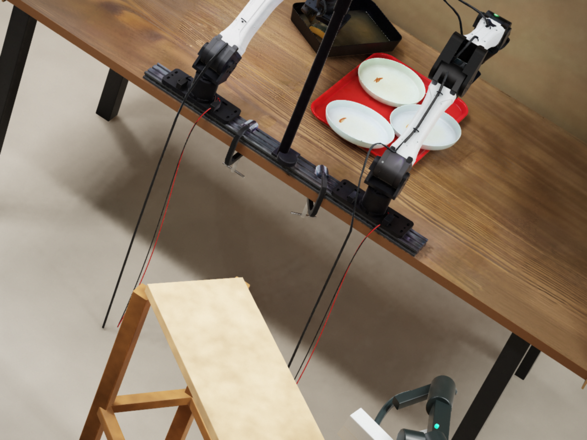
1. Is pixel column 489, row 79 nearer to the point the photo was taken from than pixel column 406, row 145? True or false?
false
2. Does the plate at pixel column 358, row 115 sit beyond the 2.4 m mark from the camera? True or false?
true
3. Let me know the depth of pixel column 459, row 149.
approx. 4.46 m
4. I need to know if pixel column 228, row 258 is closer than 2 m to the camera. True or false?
false
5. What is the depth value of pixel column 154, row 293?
approx. 3.59 m
